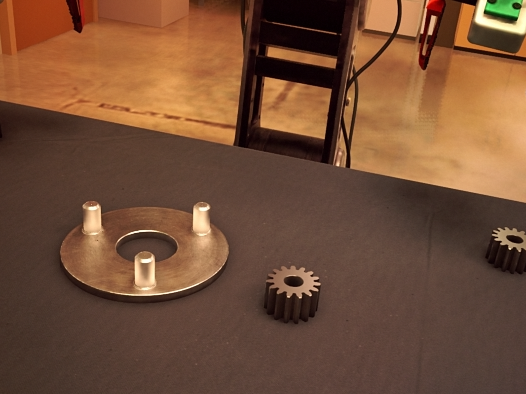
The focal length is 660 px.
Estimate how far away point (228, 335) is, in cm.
47.9
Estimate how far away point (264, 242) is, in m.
0.598
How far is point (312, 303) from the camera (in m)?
0.502
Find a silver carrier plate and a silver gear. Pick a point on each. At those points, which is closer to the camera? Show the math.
Silver carrier plate: pixel (205, 247), depth ≈ 56.4 cm
Silver gear: pixel (294, 295), depth ≈ 49.3 cm
Compare the depths: 49.3 < 56.4
Closer to the camera: silver gear
